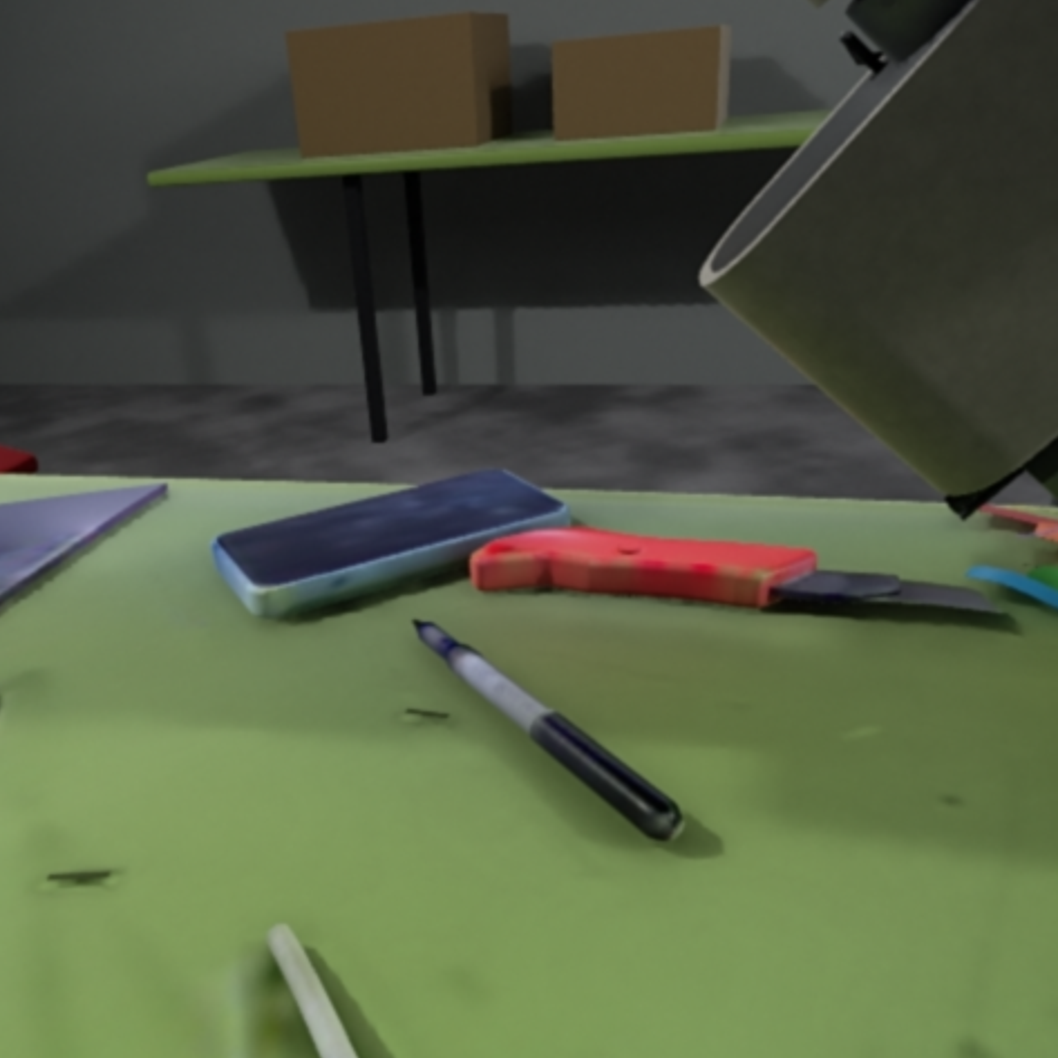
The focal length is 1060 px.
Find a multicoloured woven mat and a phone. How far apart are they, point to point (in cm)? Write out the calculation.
Multicoloured woven mat: at (1052, 580), depth ≈ 39.5 cm
Phone: at (298, 571), depth ≈ 43.7 cm
Offset across the image ≈ 28.6 cm
Depth offset = 43.7 - 39.5 = 4.2 cm
Distance = sqrt(offset across the image^2 + depth offset^2) = sqrt(28.6^2 + 4.2^2) = 28.9 cm
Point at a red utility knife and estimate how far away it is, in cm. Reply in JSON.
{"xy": [546, 562], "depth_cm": 43.0}
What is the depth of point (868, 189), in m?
0.223
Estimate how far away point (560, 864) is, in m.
0.288
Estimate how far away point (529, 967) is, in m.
0.256
